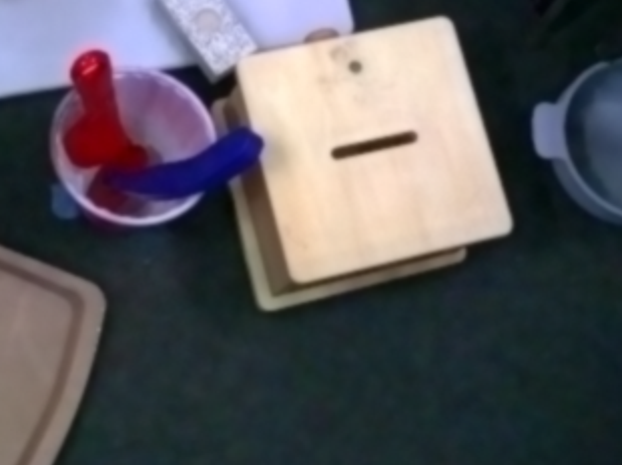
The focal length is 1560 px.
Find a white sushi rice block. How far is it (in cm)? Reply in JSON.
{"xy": [211, 37], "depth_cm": 107.4}
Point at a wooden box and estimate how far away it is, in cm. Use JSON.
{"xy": [354, 129], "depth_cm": 98.6}
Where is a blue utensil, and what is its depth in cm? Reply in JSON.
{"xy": [193, 175], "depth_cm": 94.7}
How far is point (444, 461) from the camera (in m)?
1.04
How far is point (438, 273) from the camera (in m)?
1.08
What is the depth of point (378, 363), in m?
1.06
